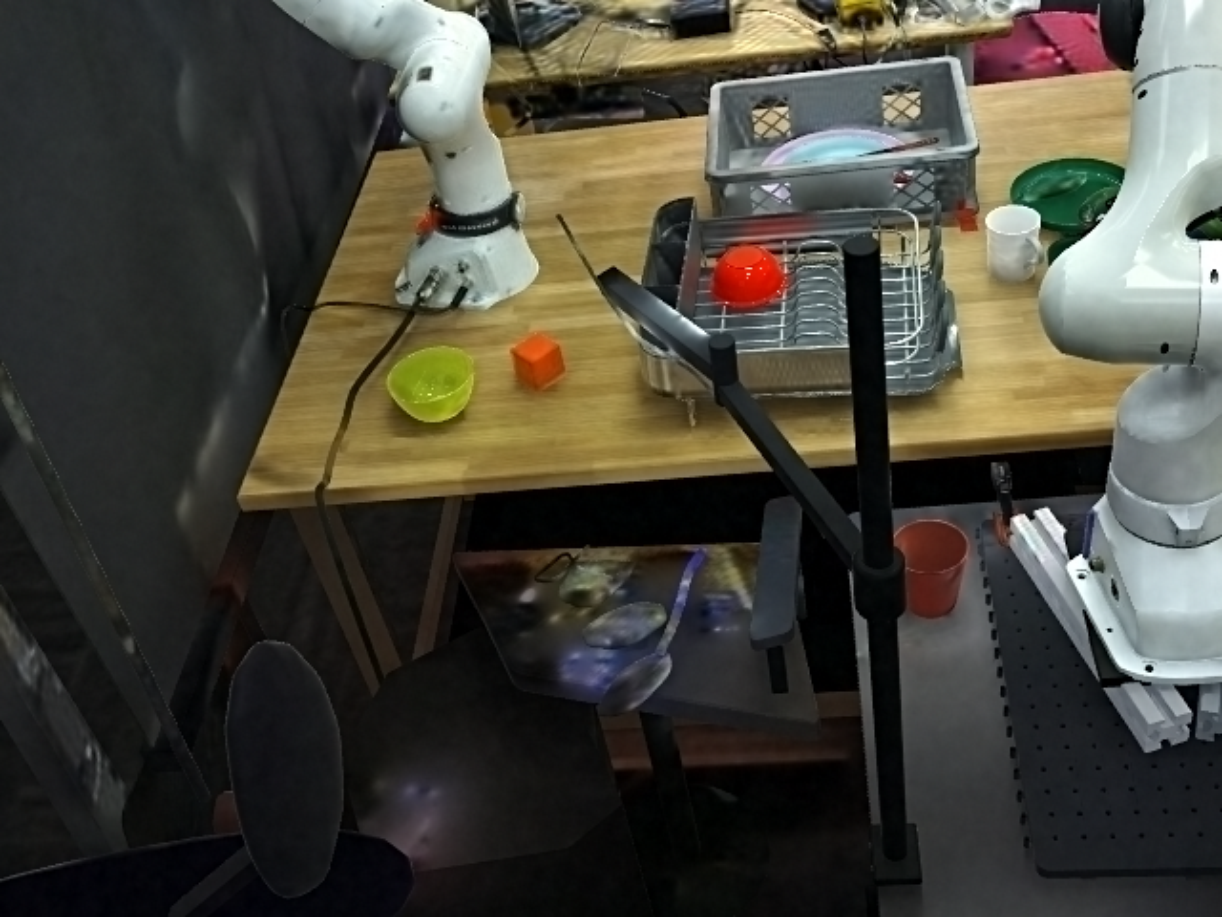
The overall length of the white mug works out to 11 cm.
The estimated depth of the orange cube from the camera is 194 cm.
Measured across, the white mug comes to 7 cm.
The width across the red bowl at (749, 274) works out to 10 cm.
By my estimate, the red bowl at (749, 274) is 192 cm from the camera.
